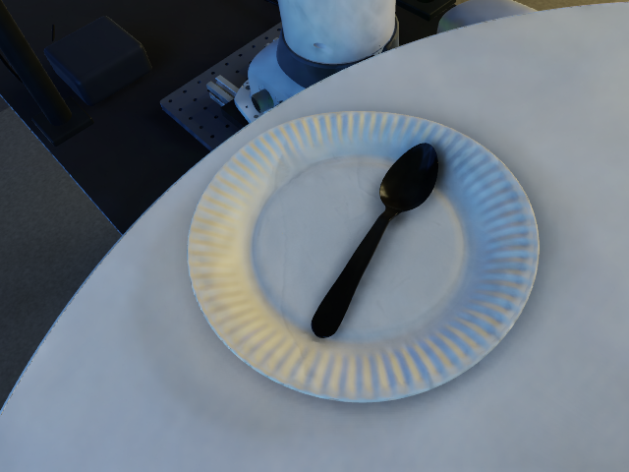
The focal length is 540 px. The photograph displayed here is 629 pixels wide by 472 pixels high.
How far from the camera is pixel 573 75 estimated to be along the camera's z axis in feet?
1.435

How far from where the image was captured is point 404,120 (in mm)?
405

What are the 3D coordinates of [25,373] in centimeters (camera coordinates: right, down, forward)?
(-18.2, 8.6, 33.6)

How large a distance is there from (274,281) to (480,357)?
0.133m

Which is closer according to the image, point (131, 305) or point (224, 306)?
point (224, 306)

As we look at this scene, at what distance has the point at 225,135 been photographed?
0.711 meters

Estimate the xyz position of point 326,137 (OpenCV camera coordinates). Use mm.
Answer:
(9, -75, 409)

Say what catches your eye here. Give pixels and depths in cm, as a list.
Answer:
- black plastic spoon (417, 164): 38.6 cm

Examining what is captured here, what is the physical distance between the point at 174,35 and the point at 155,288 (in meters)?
0.625

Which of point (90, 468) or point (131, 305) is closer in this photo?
point (90, 468)

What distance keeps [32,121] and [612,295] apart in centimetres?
77.4

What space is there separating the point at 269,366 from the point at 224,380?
3.5 centimetres

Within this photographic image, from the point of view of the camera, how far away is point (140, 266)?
0.372m

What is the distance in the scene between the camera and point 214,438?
30.3 centimetres

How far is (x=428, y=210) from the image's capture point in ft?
1.218

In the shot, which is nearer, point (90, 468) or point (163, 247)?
point (90, 468)

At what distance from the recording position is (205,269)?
34.4 cm

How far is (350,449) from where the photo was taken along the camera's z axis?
0.964 feet
